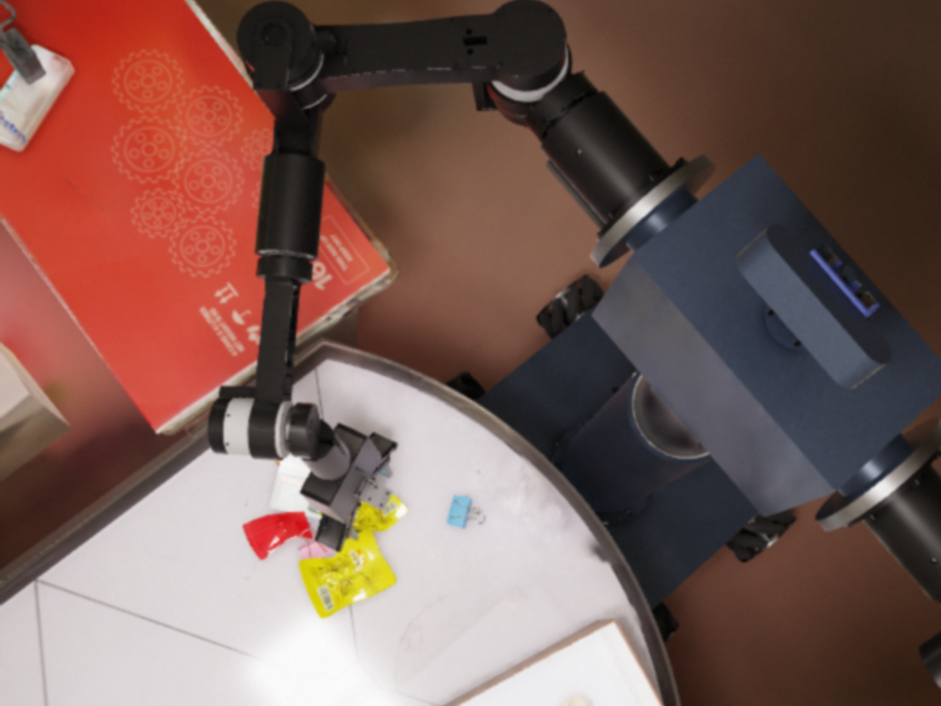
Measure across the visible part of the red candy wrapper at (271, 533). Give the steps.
Physical size ~ 7.8 cm
Endpoints: (250, 543), (306, 518)
Size in pixels = sqrt((306 - 250)**2 + (543 - 518)**2) = 61 px
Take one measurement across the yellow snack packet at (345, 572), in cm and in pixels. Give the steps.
Physical size ~ 10.6 cm
Endpoints: (307, 591), (383, 555)
Size in pixels = sqrt((383 - 307)**2 + (591 - 555)**2) = 84 px
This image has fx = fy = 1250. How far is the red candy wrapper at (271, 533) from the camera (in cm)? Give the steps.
Depth = focal length * physical size / size in pixels = 1250 * 7.8 / 61 = 159.8 cm
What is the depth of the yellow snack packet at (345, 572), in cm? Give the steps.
Depth = focal length * physical size / size in pixels = 1250 * 10.6 / 84 = 157.7 cm
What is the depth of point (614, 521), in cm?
218.5
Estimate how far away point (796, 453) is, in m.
1.223
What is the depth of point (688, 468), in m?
1.697
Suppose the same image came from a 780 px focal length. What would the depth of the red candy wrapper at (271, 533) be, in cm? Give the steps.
Depth = focal length * physical size / size in pixels = 780 * 7.8 / 61 = 99.7 cm
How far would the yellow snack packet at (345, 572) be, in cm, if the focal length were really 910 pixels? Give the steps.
Depth = focal length * physical size / size in pixels = 910 * 10.6 / 84 = 114.8 cm
